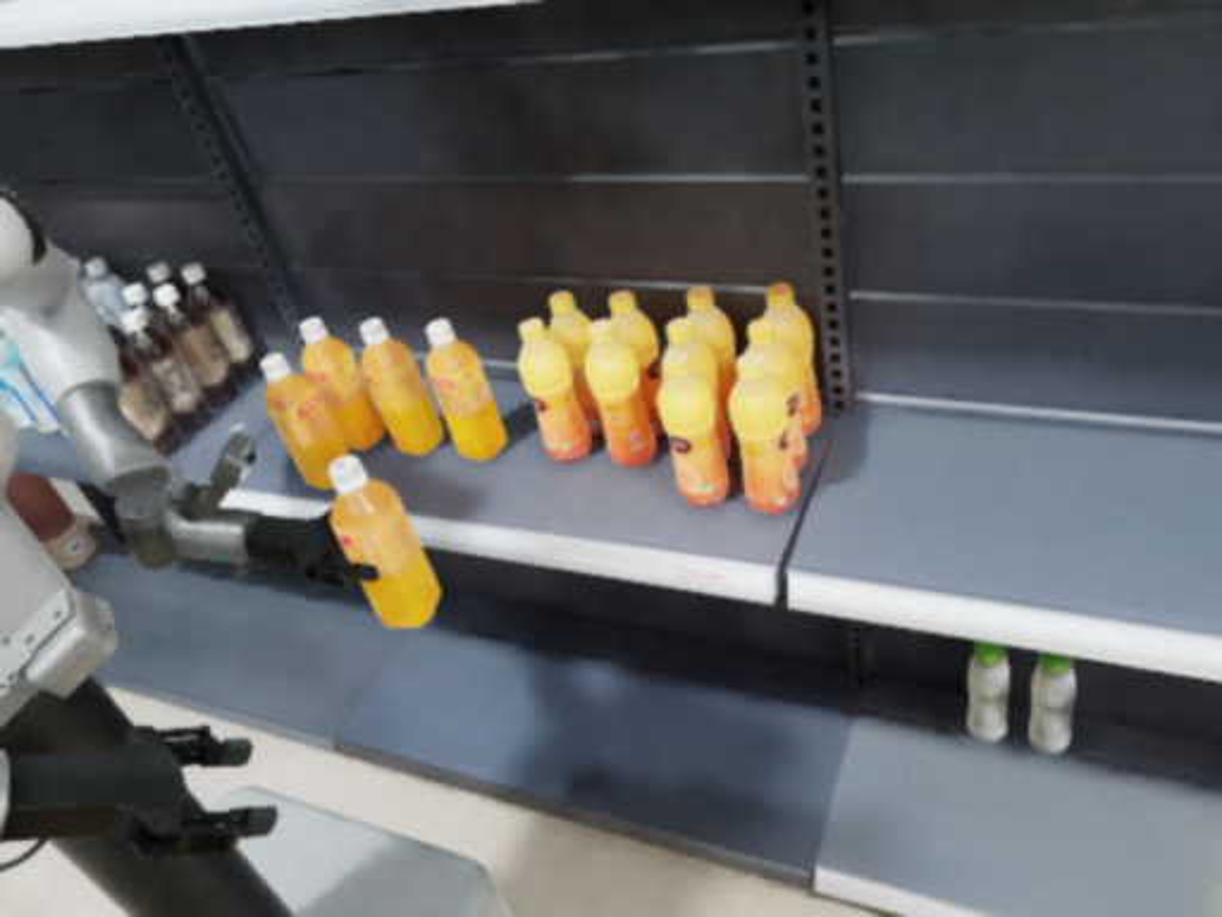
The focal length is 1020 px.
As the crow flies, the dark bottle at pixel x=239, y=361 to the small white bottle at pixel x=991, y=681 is 1.3 metres.
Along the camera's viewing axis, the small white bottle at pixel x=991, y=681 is 1.5 metres out.
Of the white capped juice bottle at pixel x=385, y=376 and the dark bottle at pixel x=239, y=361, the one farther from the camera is the dark bottle.
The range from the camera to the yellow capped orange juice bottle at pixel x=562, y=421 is 1.3 metres.
